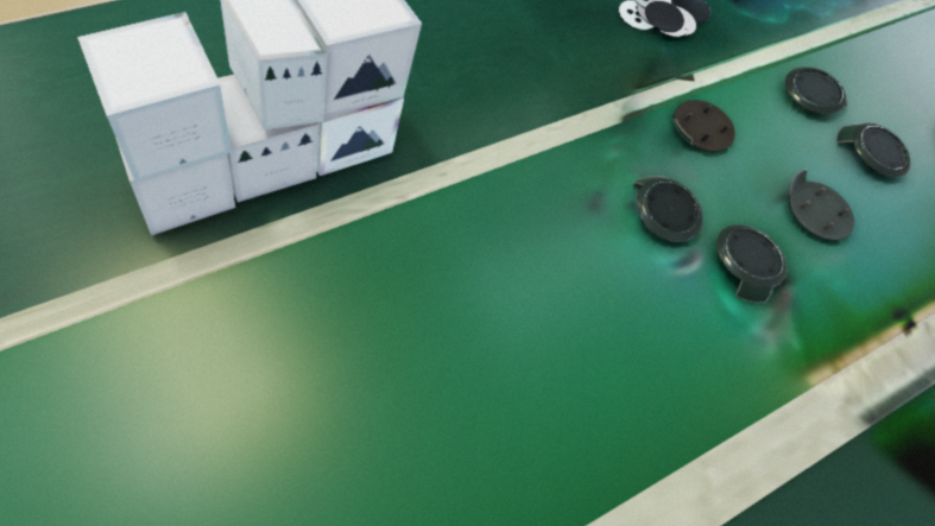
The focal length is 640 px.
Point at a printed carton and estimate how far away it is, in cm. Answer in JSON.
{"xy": [185, 128], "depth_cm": 59.3}
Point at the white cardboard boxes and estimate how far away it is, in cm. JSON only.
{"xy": [189, 197], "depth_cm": 69.0}
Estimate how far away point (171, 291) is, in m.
0.69
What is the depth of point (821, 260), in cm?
81.1
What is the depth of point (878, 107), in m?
0.96
